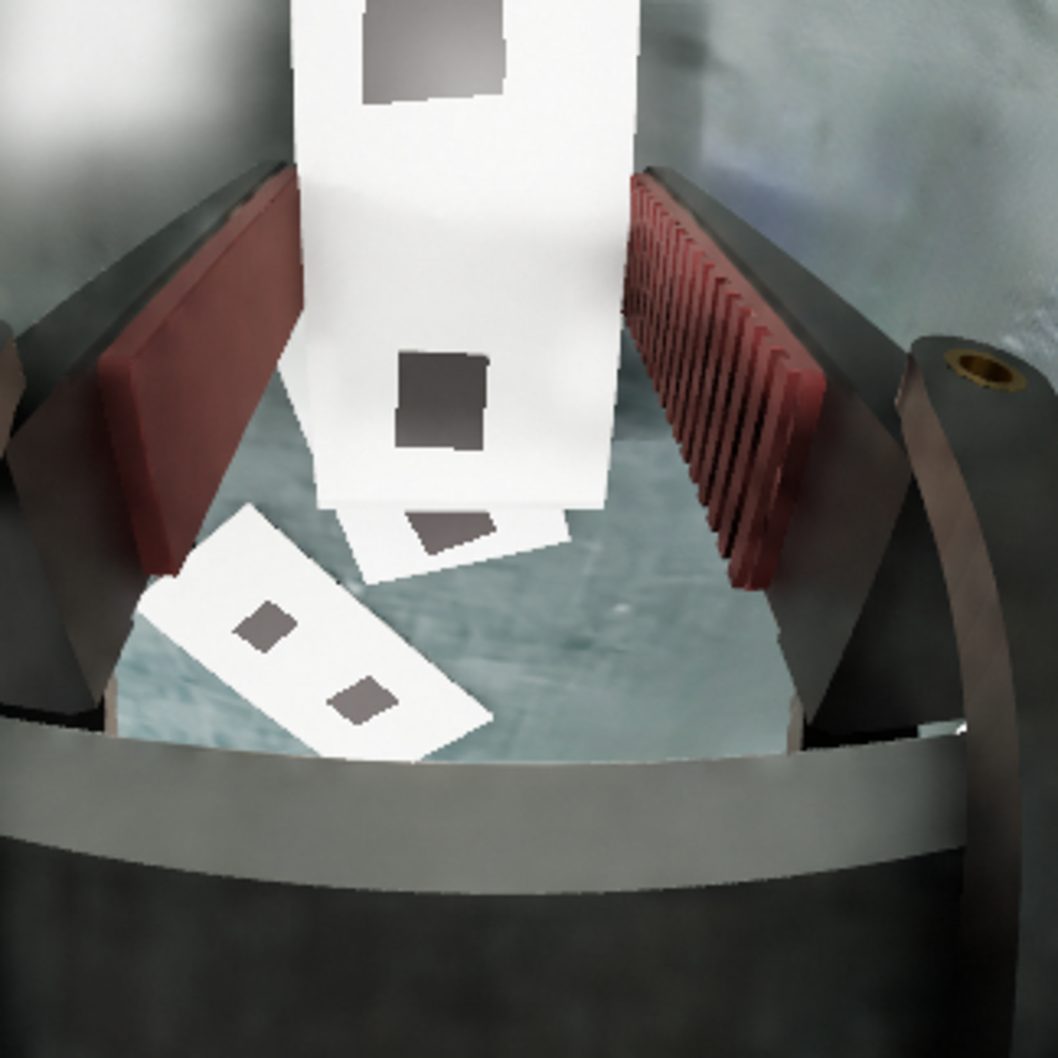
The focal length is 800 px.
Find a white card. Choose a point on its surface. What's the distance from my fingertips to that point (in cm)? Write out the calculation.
Where the fingertips would meet: pixel (464, 231), depth ~ 12.1 cm
White card: pixel (494, 50), depth ~ 10.4 cm
Forward = object depth - fingertip depth = 10.4 - 12.1 = -1.7 cm
Right of the fingertips ~ 0.4 cm
Down from the fingertips ~ -2.3 cm
Total distance = sqrt(forward**2 + right**2 + down**2) = sqrt((-1.7)**2 + 0.4**2 + (-2.3)**2) = 2.9 cm
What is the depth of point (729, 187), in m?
0.148
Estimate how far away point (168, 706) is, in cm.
21.9
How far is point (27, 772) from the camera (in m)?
0.024
